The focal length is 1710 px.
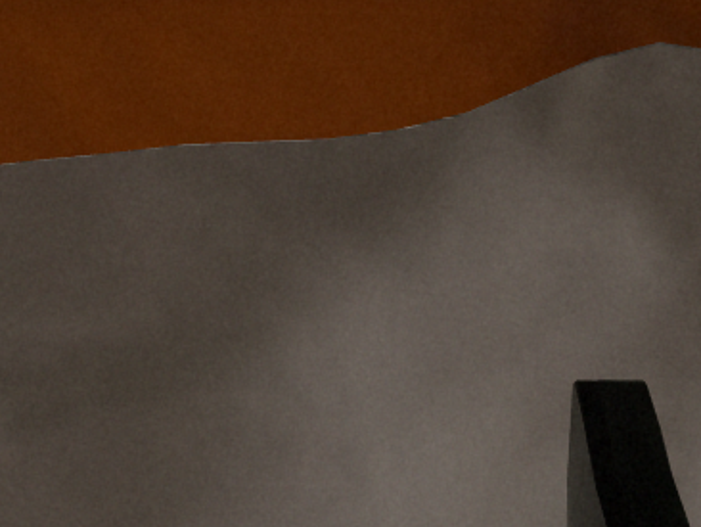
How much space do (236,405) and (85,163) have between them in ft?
0.231

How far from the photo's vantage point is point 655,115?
234 mm

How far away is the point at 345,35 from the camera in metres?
0.106

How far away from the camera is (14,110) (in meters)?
0.104

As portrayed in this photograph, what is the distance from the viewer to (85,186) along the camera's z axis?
308 millimetres

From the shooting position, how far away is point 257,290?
0.281 m

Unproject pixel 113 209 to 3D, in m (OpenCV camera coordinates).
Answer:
(-0.042, -0.010, 0.303)

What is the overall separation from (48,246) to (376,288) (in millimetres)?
59

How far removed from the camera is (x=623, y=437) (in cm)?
14.8

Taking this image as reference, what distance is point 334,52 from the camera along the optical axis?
106mm

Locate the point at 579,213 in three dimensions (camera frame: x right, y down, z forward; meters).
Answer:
(0.033, -0.007, 0.248)

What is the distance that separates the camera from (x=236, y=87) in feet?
0.343

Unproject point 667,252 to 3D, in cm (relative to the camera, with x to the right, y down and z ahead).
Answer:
(4.2, -0.2, 22.7)

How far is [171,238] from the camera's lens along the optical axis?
294 millimetres
